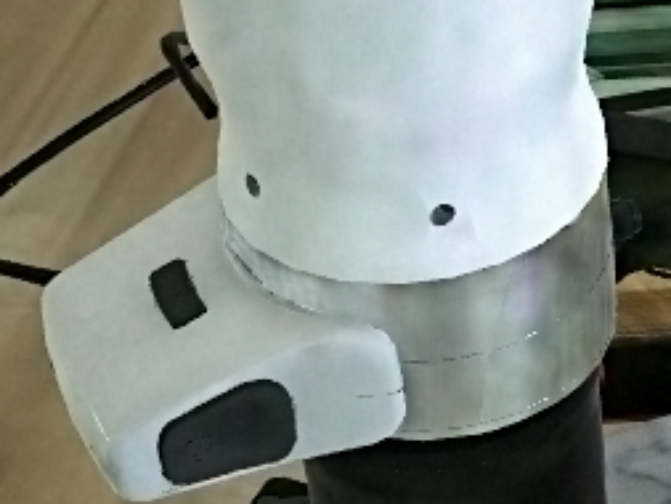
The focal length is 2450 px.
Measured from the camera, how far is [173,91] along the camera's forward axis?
2636mm

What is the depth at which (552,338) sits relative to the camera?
538 millimetres

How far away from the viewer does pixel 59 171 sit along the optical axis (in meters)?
2.555

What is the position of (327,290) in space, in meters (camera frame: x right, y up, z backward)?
(-0.002, -0.008, -0.524)

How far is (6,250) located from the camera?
246.5 centimetres

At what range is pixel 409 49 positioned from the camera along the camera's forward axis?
18.93 inches

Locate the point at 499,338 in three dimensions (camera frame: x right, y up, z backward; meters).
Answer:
(0.035, -0.019, -0.530)

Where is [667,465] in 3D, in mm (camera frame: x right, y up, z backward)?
(142, -92, -1045)

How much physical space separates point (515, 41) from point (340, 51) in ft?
0.117

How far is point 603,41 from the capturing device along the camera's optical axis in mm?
1146

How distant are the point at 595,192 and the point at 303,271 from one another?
0.066 metres

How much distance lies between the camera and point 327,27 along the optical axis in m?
0.479

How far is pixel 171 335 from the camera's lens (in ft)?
1.782

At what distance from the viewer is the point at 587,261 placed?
538mm

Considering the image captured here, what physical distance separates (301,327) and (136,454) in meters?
0.045

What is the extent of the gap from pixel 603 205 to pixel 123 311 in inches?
4.33
